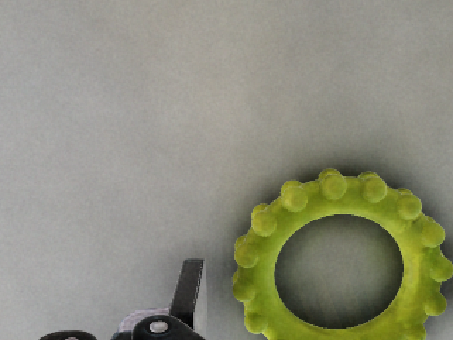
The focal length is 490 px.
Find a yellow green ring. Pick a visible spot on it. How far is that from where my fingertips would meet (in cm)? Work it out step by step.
Where the fingertips would meet: at (334, 266), depth ~ 16.9 cm
Yellow green ring: at (311, 202), depth ~ 14.5 cm
Ahead = object depth - fingertip depth = 14.5 - 16.9 = -2.4 cm
Right of the fingertips ~ -1.2 cm
Down from the fingertips ~ -2.3 cm
Total distance = sqrt(ahead**2 + right**2 + down**2) = sqrt((-2.4)**2 + (-1.2)**2 + (-2.3)**2) = 3.5 cm
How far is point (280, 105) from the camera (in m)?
0.149
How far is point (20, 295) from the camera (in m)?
0.167
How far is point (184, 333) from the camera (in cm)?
10.8
